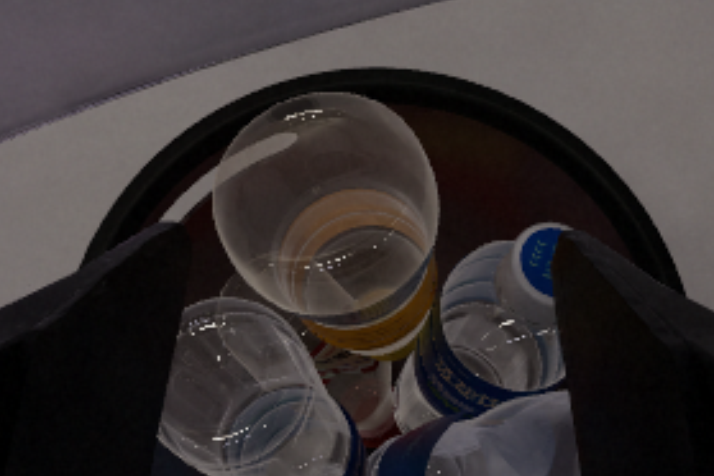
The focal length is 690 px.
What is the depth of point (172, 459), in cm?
27.4
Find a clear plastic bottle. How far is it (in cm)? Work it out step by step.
Location: (293, 172)
Edges: (214, 223), (437, 223)
Apparent size = 437 - 214 = 223 px
Real size: about 6.4 cm
Distance = focal length * real size / apparent size = 690 * 6.4 / 223 = 19.8 cm
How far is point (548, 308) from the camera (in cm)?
20.8
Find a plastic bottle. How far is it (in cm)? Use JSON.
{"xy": [239, 408], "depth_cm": 23.3}
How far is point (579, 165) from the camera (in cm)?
21.0
